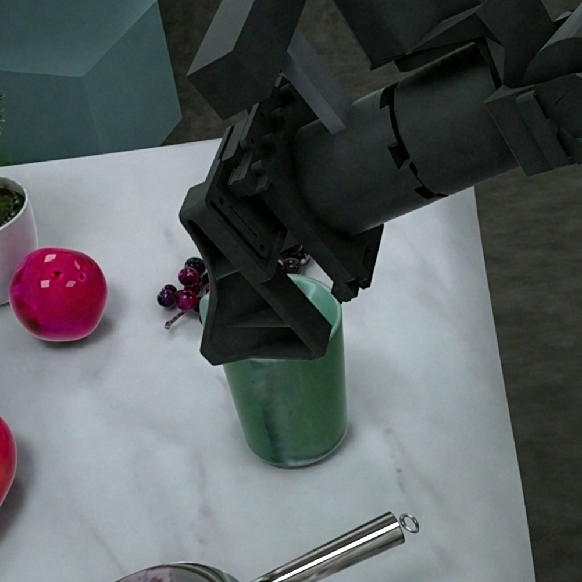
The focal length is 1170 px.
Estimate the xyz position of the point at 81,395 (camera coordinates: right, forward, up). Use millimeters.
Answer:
(-163, 906, -81)

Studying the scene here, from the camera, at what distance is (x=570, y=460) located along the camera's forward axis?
1728 millimetres

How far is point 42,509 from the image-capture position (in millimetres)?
820

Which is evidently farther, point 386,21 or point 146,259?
point 146,259

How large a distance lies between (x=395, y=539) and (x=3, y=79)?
6.032 ft

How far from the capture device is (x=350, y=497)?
79.4 cm

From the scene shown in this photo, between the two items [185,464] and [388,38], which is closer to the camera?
[388,38]

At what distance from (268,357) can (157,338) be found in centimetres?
38.3

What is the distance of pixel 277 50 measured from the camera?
1.612ft

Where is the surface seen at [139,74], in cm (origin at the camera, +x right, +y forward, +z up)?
(-31.5, 242.5, 45.1)

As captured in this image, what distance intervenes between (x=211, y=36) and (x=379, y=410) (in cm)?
42.3

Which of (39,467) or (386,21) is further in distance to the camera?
(39,467)

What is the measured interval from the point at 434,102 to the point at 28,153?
202.1 cm

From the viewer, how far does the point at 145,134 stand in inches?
97.72

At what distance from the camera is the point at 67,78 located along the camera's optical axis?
2240mm

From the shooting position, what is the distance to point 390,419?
0.845 m

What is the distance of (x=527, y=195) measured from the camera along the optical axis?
2240mm
